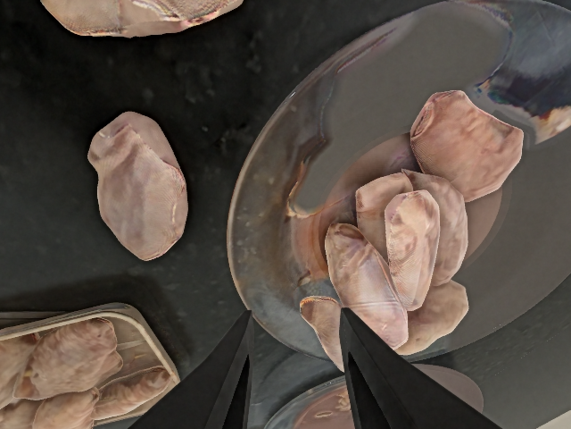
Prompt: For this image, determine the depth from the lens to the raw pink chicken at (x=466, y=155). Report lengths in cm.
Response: 15.0cm.

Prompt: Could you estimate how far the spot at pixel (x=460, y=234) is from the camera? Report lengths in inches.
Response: 7.0in.

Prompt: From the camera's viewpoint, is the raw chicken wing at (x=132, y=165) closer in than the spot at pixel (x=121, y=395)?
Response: Yes.

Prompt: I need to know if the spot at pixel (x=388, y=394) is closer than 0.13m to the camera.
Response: Yes.

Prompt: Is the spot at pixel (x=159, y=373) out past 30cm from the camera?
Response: No.

